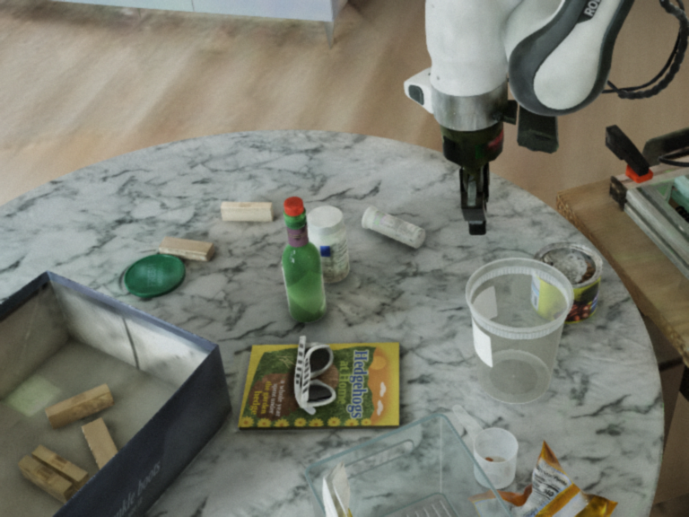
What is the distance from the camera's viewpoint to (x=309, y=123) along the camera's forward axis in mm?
2953

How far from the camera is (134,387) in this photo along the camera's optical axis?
1.14 meters

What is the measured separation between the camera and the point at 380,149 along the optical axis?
1.49 meters

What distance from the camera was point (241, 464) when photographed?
1.04 metres

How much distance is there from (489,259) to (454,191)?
0.16m

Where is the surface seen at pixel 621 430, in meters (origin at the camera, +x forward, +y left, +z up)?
(1.037, -0.307, -0.191)

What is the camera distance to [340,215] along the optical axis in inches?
47.67

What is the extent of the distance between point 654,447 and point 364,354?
0.35 metres

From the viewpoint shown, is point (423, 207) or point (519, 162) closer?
point (423, 207)

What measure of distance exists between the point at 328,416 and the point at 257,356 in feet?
0.44

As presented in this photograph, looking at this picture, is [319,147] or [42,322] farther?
[319,147]

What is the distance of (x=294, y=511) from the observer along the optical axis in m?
0.99

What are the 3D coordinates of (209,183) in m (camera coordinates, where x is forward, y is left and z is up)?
(1.454, 0.210, 0.117)

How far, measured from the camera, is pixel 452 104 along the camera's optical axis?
105.0 centimetres

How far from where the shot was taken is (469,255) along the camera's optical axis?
1.28 meters

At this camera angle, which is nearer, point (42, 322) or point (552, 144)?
point (552, 144)

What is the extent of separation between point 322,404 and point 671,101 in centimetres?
220.6
